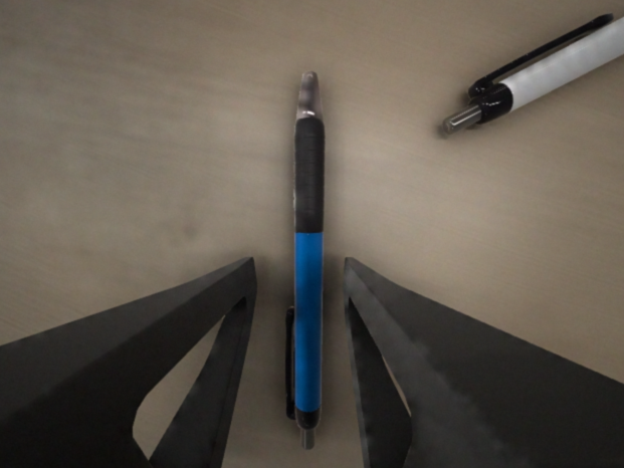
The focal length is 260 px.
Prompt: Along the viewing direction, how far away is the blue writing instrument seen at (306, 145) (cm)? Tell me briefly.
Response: About 8.8 centimeters from the camera.

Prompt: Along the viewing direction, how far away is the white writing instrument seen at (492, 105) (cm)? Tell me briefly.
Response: About 8.5 centimeters from the camera.

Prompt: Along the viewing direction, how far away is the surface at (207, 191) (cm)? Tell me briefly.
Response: About 10.2 centimeters from the camera.

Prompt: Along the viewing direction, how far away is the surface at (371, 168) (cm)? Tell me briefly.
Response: About 9.9 centimeters from the camera.

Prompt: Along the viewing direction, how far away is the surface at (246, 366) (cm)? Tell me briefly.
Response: About 10.9 centimeters from the camera.

